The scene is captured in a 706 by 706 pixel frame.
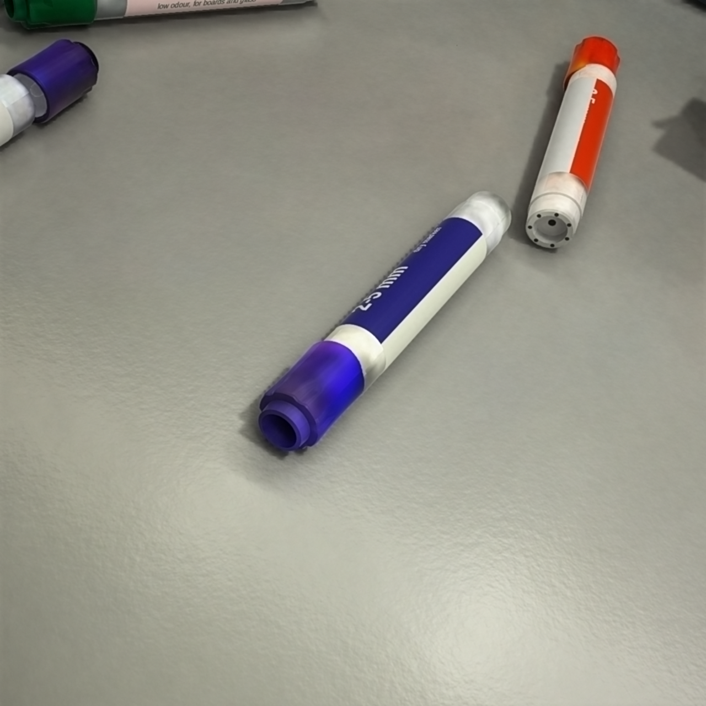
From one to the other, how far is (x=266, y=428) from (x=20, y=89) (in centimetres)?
14.0

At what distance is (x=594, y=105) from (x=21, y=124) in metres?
0.199

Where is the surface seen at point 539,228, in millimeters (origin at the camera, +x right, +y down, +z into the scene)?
(62, -41, 389)

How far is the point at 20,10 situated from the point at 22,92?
58 millimetres

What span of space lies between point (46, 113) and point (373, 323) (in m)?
0.133

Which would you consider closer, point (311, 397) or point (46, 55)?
point (311, 397)

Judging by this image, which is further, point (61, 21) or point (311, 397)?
point (61, 21)

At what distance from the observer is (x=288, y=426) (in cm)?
30.8

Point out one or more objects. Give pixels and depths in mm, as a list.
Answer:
- blue marker [458,249]: 353 mm
- red marker [571,178]: 390 mm

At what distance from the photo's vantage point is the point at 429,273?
13.45 inches

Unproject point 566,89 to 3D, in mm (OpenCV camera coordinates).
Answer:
(82, -101, 452)

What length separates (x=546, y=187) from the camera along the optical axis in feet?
1.270

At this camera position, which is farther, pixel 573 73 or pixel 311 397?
pixel 573 73

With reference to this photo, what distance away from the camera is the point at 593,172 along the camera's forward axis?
15.93 inches

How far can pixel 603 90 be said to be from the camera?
0.432m

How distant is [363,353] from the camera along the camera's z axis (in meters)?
0.314

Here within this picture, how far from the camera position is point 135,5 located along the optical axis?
42.2cm

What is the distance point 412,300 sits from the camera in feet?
1.093
